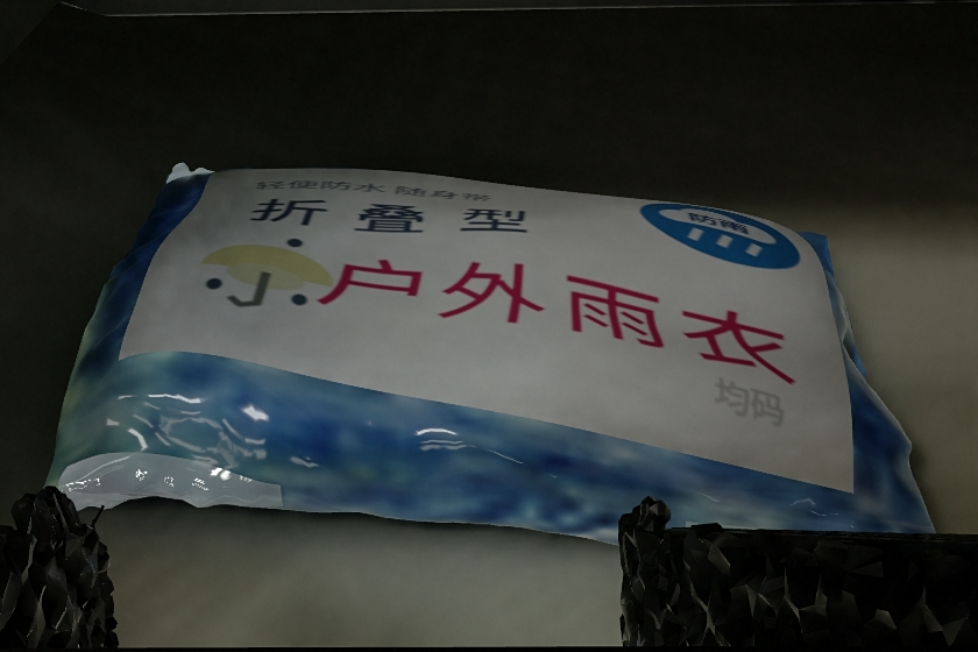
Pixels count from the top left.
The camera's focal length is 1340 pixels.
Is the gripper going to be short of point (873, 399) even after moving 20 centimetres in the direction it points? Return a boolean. false
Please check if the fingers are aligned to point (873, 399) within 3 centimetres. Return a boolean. false
